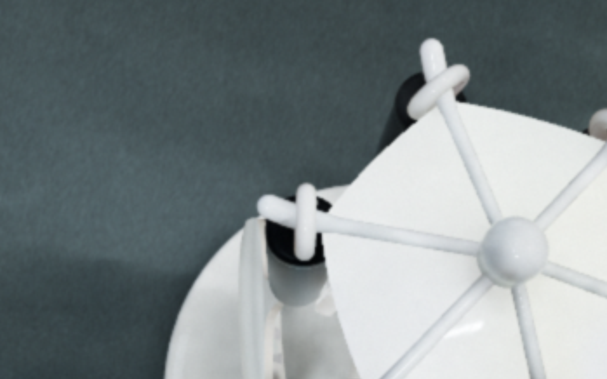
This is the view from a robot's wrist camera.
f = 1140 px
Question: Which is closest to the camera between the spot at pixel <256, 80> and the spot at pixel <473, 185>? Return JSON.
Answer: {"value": "spot at pixel <473, 185>"}

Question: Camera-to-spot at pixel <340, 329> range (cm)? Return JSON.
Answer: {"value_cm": 37.6}

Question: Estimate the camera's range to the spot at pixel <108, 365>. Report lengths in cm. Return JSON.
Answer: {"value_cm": 38.0}

